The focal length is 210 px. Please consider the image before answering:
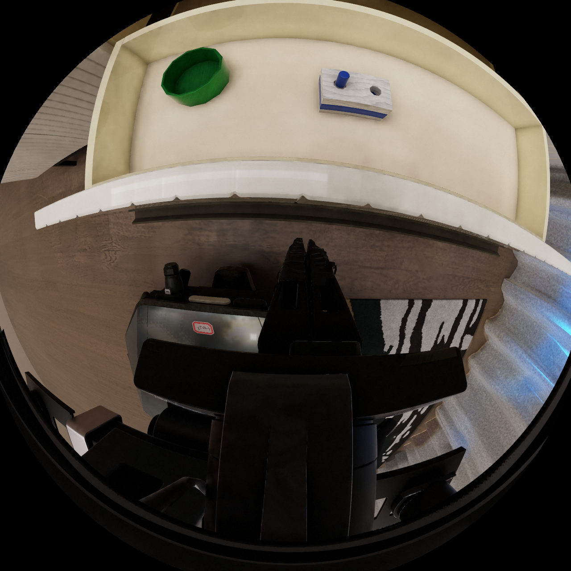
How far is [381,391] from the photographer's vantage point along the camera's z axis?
4.7 centimetres

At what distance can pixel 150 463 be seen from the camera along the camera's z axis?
0.430 feet

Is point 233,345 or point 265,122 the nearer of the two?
point 265,122

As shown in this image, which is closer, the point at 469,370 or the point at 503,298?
the point at 503,298

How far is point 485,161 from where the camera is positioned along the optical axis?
143 millimetres

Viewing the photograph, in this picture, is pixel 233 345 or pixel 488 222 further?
pixel 233 345

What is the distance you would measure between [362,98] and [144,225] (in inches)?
23.92

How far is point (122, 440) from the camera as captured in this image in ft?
0.484

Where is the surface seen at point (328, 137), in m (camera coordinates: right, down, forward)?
(0.040, -0.138, 0.158)

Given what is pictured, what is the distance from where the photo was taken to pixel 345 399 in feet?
0.131

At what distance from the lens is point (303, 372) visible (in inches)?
2.02

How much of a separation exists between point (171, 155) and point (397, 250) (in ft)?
1.782

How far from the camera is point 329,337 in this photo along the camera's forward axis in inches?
2.72

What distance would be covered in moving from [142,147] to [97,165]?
60mm

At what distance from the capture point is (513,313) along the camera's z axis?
0.482m

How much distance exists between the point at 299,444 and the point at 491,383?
3.339ft

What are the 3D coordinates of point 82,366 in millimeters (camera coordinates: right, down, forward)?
(-1293, 518, 802)

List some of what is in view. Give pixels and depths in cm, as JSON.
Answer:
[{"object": "green round container", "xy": [197, 74], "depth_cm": 12.4}, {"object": "small rectangular block", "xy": [352, 102], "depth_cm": 11.9}, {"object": "cabinet drawer", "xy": [255, 151], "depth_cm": 16.5}]
